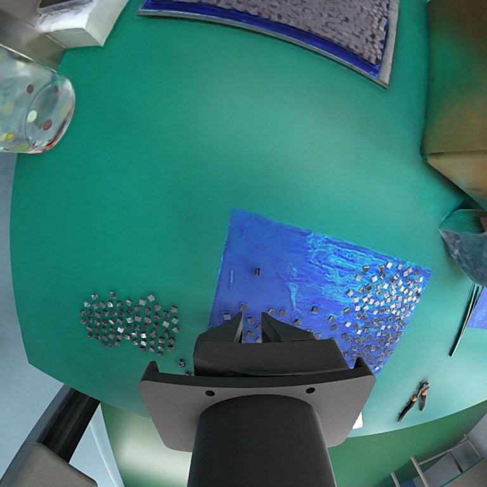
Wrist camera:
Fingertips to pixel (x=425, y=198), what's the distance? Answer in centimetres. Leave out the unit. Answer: 20.9
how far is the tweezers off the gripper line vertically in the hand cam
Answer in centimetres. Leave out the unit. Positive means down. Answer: +1.9
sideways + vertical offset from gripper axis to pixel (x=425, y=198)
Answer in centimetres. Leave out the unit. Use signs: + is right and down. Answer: [+18.0, -10.2]
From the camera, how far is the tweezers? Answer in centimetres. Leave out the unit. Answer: 21.8
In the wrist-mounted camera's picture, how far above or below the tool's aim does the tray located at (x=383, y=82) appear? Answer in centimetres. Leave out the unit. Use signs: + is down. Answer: -21.2
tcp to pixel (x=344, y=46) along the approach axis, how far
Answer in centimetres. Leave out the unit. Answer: 1.9
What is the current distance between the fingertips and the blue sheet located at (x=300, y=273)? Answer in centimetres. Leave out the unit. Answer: 5.8
